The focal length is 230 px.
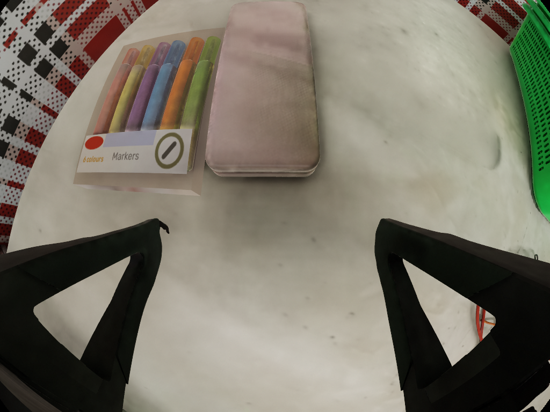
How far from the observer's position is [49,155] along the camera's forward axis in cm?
15.1

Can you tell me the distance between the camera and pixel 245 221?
0.14 m

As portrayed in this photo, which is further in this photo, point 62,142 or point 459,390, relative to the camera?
point 62,142

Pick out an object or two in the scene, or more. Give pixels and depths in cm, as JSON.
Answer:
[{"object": "green basket", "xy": [536, 184], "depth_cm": 13.2}, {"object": "pink case", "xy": [276, 53], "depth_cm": 13.9}]

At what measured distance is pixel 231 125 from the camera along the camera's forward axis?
131 mm

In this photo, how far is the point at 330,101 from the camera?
15.5 cm

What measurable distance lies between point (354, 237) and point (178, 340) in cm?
13.7

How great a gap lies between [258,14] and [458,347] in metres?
0.33

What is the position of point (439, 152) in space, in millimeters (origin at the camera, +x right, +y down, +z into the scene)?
(131, -43, 150)

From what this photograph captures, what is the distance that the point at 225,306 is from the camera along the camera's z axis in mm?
134

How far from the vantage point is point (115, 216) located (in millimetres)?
142

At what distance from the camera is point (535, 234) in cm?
13.8

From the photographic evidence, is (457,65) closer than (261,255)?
No

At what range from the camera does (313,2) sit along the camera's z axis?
17.5cm

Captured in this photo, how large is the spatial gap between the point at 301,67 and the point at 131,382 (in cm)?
27.1

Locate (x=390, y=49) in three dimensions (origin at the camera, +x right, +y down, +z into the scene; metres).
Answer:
(0.109, -0.148, 0.165)

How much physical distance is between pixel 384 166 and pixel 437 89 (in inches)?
4.37
